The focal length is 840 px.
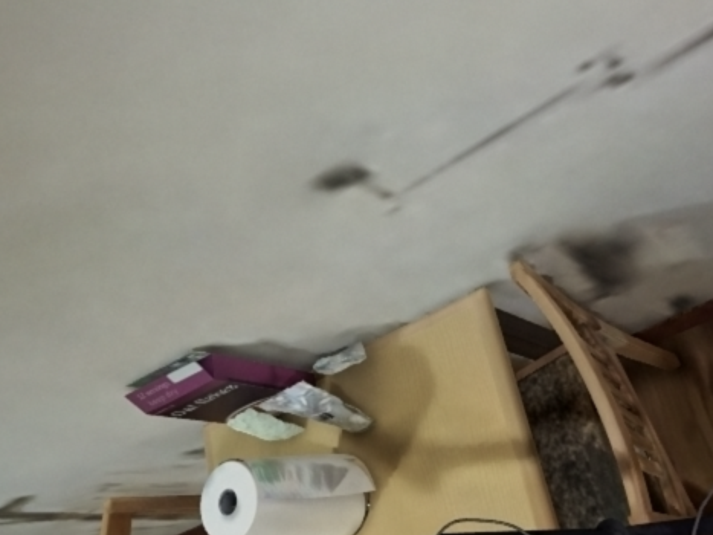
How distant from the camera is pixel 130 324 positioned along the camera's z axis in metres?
1.410

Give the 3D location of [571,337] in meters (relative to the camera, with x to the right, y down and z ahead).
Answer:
(0.337, 0.109, 1.303)

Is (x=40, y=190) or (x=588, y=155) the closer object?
(x=40, y=190)

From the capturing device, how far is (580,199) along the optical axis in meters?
1.365

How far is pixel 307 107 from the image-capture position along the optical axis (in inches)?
39.64

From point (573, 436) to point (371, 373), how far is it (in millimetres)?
438

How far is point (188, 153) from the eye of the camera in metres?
1.038

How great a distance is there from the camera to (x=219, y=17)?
851mm

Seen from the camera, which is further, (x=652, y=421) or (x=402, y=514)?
(x=652, y=421)

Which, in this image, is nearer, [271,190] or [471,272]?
[271,190]

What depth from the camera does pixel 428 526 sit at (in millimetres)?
1507

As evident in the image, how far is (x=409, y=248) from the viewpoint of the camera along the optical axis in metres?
1.386

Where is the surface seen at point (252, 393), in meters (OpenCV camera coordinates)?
(-0.196, 0.239, 1.638)

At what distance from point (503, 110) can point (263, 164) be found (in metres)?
0.321

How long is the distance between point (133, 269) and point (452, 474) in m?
0.661

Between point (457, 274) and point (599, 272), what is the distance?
33.5 cm

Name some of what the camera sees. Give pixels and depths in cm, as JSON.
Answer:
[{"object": "chair", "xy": [119, 517], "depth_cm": 190.8}, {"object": "white paper towel roll", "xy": [283, 492], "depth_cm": 142.5}, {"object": "silver foil bag", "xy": [338, 413], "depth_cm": 159.7}]

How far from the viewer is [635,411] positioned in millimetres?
1539
